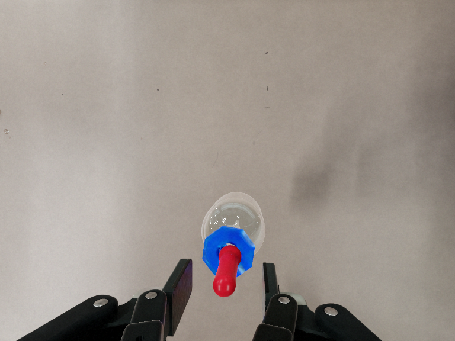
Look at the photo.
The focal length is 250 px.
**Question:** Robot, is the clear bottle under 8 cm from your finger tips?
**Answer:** yes

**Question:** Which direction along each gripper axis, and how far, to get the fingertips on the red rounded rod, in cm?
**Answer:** right: 0.2, up: 0.8, forward: 0.8

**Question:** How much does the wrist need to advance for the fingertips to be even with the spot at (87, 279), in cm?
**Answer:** 12.7

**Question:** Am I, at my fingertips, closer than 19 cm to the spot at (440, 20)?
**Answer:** no

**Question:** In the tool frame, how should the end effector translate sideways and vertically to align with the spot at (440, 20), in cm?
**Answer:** right: 21.1, up: 21.2

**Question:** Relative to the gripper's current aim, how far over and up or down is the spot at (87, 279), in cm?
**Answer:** left: 17.4, down: 7.2

